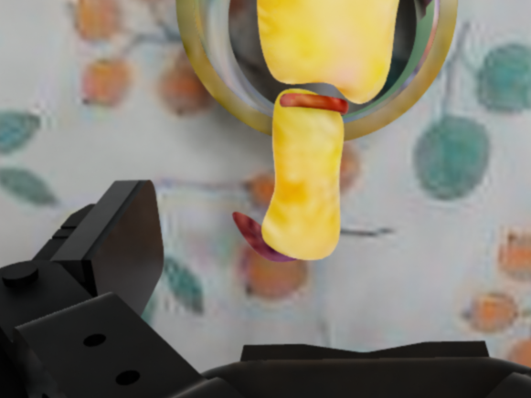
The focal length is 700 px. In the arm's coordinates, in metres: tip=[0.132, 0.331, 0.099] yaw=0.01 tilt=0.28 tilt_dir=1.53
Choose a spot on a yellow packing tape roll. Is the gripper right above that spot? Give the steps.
Yellow packing tape roll: pixel (207, 26)
Spot straight below the gripper: (352, 156)
Offset right in the image ≈ -0.050 m
Offset up in the image ≈ 0.049 m
Image right, in the arm's axes = (cos(yaw), sin(yaw)) = (cos(0.01), sin(0.01)) = (1.000, 0.010)
Image up, in the arm's axes = (-sin(yaw), cos(yaw)) = (-0.010, 1.000)
Move = offset right × image right + offset up × image up = -0.050 × (1.000, 0.010) + 0.049 × (-0.010, 1.000) = (-0.050, 0.049) m
Target = tip + move = (0.132, 0.331) + (-0.050, 0.049) = (0.082, 0.380) m
Distance to move = √((-0.050)² + 0.049²) = 0.070 m
Lined up (within 0.02 m)? 0.070 ≥ 0.02, so no
